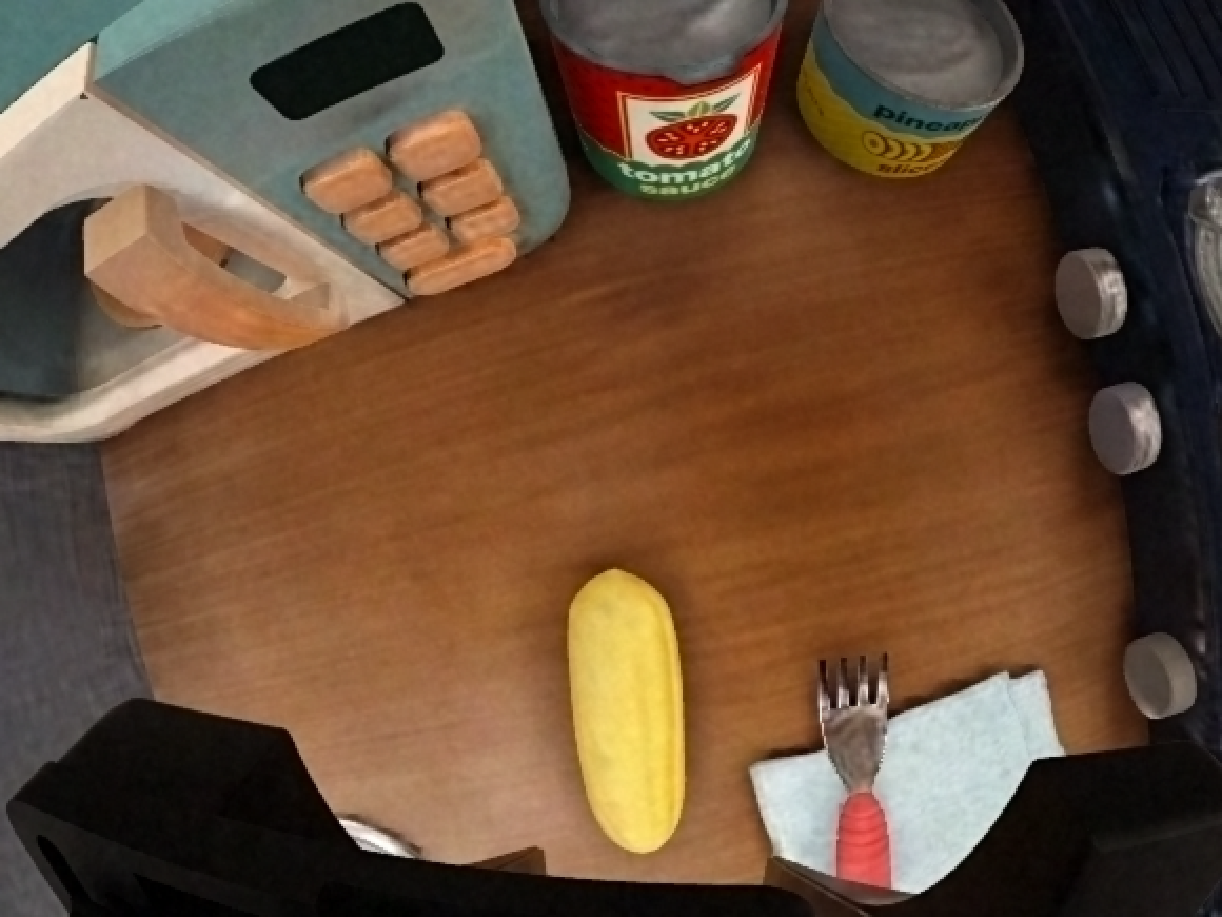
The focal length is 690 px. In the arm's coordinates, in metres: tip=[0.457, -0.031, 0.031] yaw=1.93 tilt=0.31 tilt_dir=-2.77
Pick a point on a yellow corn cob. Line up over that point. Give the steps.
Yellow corn cob: at (628, 762)
Spot straight below the gripper: (658, 777)
Gap right in the image ≈ -0.009 m
Gap up in the image ≈ 0.007 m
Image right, in the arm's axes = (cos(yaw), sin(yaw)) = (cos(1.93), sin(1.93)) = (-0.352, 0.936)
Image up, in the arm's axes = (-sin(yaw), cos(yaw)) = (-0.936, -0.352)
Move = gap right × image right + gap up × image up = -0.009 × (-0.352, 0.936) + 0.007 × (-0.936, -0.352) = (-0.003, -0.011) m
New position = tip + move = (0.457, -0.031) + (-0.003, -0.011) = (0.454, -0.042) m
Distance to move = √((-0.003)² + (-0.011)²) = 0.011 m
Lined up before moving (within 0.02 m)? 0.011 < 0.02, so yes
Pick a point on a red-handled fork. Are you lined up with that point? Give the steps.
Red-handled fork: at (854, 755)
Spot straight below the gripper: (658, 777)
Gap right in the image ≈ 0.064 m
Gap up in the image ≈ 0.000 m
Image right, in the arm's axes = (cos(yaw), sin(yaw)) = (cos(1.93), sin(1.93)) = (-0.352, 0.936)
Image up, in the arm's axes = (-sin(yaw), cos(yaw)) = (-0.936, -0.352)
Move = gap right × image right + gap up × image up = 0.064 × (-0.352, 0.936) + 0.000 × (-0.936, -0.352) = (-0.023, 0.060) m
New position = tip + move = (0.457, -0.031) + (-0.023, 0.060) = (0.434, 0.029) m
Distance to move = √((-0.023)² + 0.060²) = 0.064 m
Lined up (within 0.02 m)? 0.064 ≥ 0.02, so no
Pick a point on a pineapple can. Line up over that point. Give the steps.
Pineapple can: at (900, 146)
Spot straight below the gripper: (658, 777)
Gap right in the image ≈ 0.067 m
Gap up in the image ≈ 0.197 m
Image right, in the arm's axes = (cos(yaw), sin(yaw)) = (cos(1.93), sin(1.93)) = (-0.352, 0.936)
Image up, in the arm's axes = (-sin(yaw), cos(yaw)) = (-0.936, -0.352)
Move = gap right × image right + gap up × image up = 0.067 × (-0.352, 0.936) + 0.197 × (-0.936, -0.352) = (-0.208, -0.007) m
New position = tip + move = (0.457, -0.031) + (-0.208, -0.007) = (0.249, -0.038) m
Distance to move = √((-0.208)² + (-0.007)²) = 0.208 m
Lined up before moving (within 0.02 m)? 0.208 ≥ 0.02, so no
